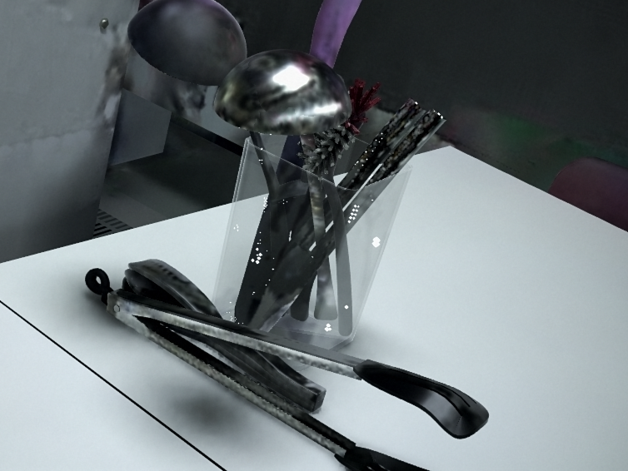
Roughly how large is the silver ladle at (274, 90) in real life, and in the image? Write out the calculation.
True size ≈ 8.0 cm
Edges: (229, 72), (346, 120)
Size in pixels = √((346 - 229)² + (120 - 72)²) = 126 px
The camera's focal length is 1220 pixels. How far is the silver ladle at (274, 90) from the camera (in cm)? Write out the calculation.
Distance = focal length × true size / size in pixels = 1220 × 8.0 / 126 = 77.5 cm
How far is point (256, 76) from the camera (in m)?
0.759
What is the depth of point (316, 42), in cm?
97.0
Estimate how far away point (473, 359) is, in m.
1.036
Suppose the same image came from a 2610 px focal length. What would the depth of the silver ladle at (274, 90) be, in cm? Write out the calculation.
Distance = focal length × true size / size in pixels = 2610 × 8.0 / 126 = 165.7 cm
